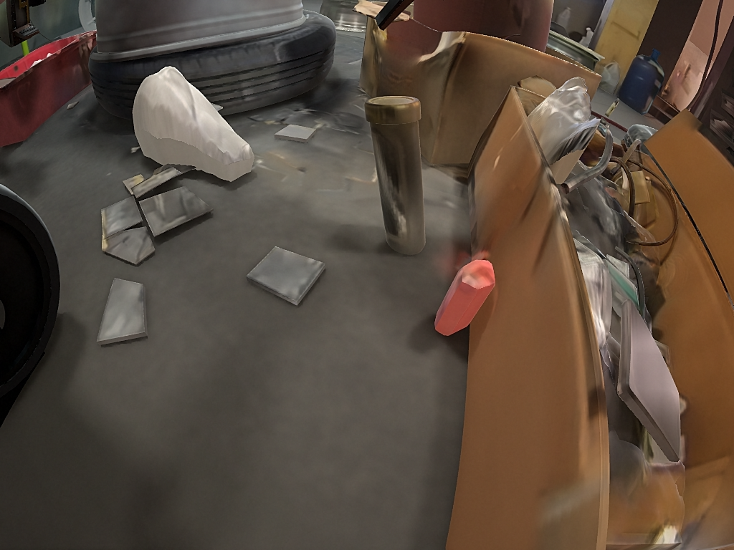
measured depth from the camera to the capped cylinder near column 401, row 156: 28.4cm
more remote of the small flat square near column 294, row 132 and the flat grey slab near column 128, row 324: the small flat square
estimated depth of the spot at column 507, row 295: 25.2cm
